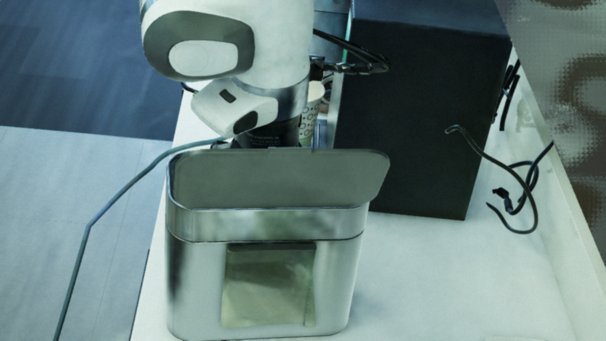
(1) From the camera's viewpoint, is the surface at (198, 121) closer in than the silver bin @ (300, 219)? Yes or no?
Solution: No.
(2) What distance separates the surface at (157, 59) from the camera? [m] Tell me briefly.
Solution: The scene depth at the surface at (157, 59) is 0.88 meters.
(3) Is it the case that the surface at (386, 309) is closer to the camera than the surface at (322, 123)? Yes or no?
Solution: Yes.
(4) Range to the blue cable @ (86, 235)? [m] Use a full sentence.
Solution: The distance from the camera to the blue cable @ (86, 235) comes out to 1.47 meters.
